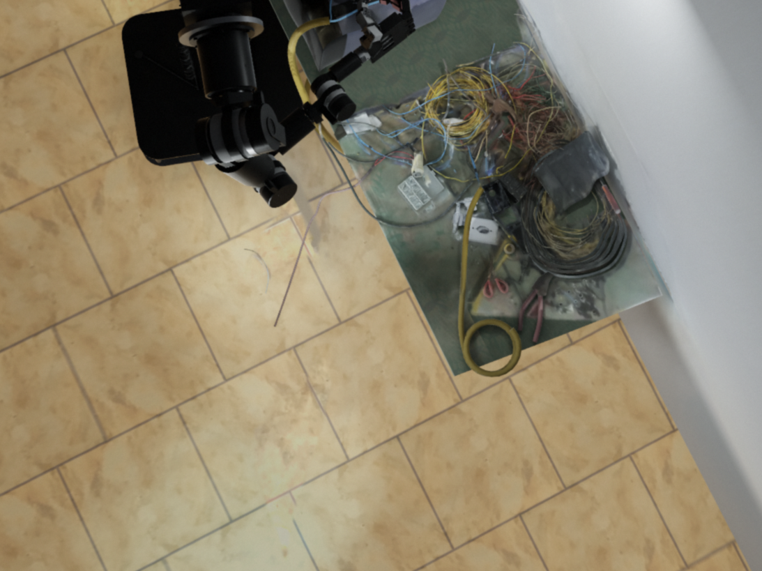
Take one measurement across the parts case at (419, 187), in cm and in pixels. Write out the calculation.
Actual size: about 12.1 cm
Edge pixels: (406, 198), (435, 176)
Size in the image = sqrt((435 - 406)^2 + (198 - 176)^2) = 36 px
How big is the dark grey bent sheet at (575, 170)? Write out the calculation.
Actual size: about 22.4 cm
Edge pixels: (546, 191), (603, 152)
Size in the image = sqrt((603 - 546)^2 + (191 - 152)^2) = 69 px
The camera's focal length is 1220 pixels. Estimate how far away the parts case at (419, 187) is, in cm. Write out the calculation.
Distance = focal length * actual size / size in the image = 1220 * 12.1 / 36 = 410.1 cm
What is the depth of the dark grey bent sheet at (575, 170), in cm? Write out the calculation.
Distance = focal length * actual size / size in the image = 1220 * 22.4 / 69 = 396.1 cm
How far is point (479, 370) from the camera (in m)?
3.916
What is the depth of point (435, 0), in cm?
379.9
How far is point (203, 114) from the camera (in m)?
4.316
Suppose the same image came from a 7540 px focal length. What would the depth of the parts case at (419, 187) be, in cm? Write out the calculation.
Distance = focal length * actual size / size in the image = 7540 * 12.1 / 36 = 2534.3 cm
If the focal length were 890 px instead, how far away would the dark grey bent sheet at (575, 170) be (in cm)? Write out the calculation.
Distance = focal length * actual size / size in the image = 890 * 22.4 / 69 = 288.9 cm
